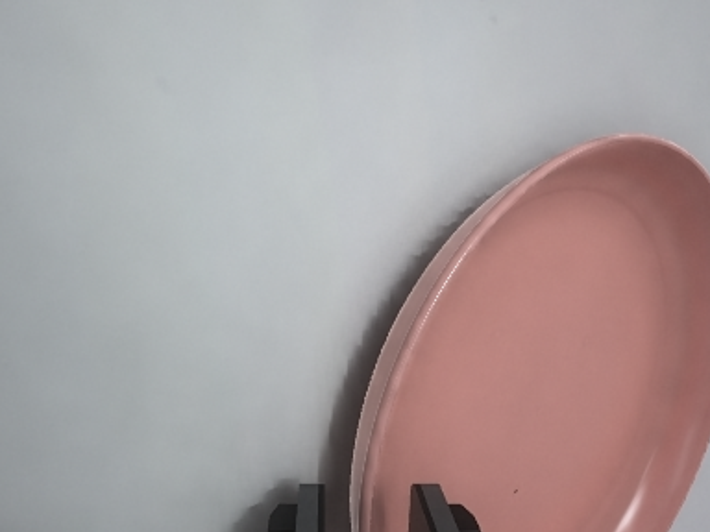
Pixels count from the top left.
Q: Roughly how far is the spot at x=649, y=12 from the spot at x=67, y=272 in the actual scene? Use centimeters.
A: 21.6
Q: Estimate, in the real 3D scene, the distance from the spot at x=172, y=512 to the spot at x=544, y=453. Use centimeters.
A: 15.0
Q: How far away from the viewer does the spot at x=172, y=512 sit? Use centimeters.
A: 14.1
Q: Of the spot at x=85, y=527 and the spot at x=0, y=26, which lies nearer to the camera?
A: spot at x=0, y=26
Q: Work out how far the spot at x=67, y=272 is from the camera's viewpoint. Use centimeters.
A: 11.6
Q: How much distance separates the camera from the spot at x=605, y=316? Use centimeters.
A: 23.5
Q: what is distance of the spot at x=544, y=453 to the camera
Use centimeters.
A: 22.9
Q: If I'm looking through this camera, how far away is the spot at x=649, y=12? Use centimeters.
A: 22.0
